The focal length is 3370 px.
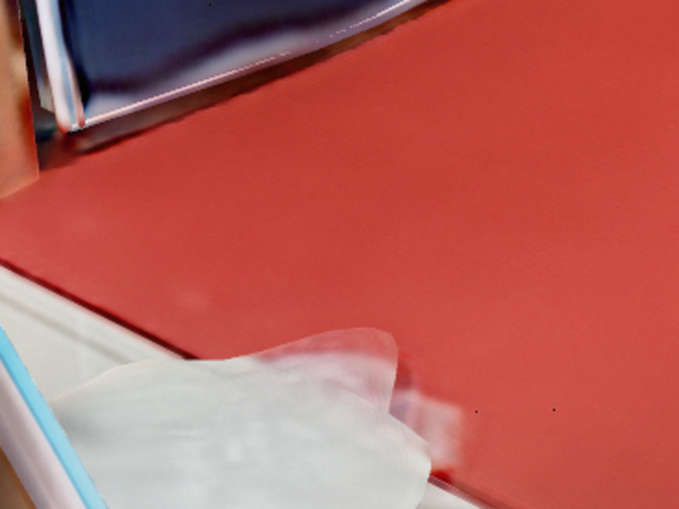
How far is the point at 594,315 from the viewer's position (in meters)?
1.197

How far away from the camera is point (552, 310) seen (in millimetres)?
1201

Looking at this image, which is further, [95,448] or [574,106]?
[574,106]

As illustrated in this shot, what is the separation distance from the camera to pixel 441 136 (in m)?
1.313

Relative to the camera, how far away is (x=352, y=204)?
4.174 feet

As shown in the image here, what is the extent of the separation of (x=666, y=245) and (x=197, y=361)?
0.197 m

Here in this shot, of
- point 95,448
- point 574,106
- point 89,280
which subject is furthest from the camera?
point 574,106

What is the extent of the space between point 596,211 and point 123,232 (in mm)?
177

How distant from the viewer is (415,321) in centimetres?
120.0

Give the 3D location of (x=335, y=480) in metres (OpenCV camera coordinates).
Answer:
(-0.001, 0.072, 1.072)

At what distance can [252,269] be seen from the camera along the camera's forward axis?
48.69 inches

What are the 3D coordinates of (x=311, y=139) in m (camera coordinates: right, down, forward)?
(-0.011, -0.045, 1.316)

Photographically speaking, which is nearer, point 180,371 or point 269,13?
point 180,371

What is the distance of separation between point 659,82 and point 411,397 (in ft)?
0.779

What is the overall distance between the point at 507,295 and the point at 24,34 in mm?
293

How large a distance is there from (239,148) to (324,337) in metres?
0.187

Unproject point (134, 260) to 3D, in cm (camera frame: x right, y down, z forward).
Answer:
(-7.6, 0.2, 124.7)

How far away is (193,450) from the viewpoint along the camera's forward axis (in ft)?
3.501

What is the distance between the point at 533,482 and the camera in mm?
1113

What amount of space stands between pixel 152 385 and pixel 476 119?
25.7 centimetres

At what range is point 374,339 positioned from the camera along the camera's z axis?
115.1 centimetres

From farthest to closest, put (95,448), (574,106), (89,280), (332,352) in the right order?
(574,106) → (89,280) → (332,352) → (95,448)
